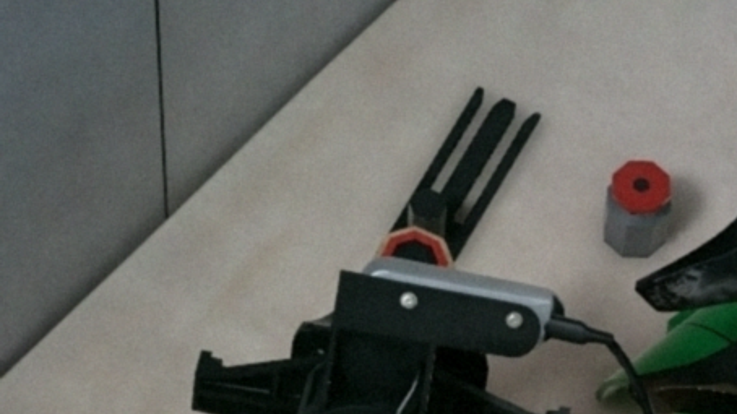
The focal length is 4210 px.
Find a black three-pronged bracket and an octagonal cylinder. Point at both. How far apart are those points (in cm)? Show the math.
Black three-pronged bracket: at (437, 221), depth ~ 204.5 cm
Octagonal cylinder: at (638, 211), depth ~ 204.4 cm
Offset in the image plane ~ 9.8 cm
Depth offset = 204.5 - 204.4 = 0.1 cm
Total distance = sqrt(offset in the image plane**2 + depth offset**2) = sqrt(9.8**2 + 0.1**2) = 9.8 cm
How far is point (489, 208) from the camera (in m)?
2.089
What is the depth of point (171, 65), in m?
1.988
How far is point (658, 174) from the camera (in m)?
2.052
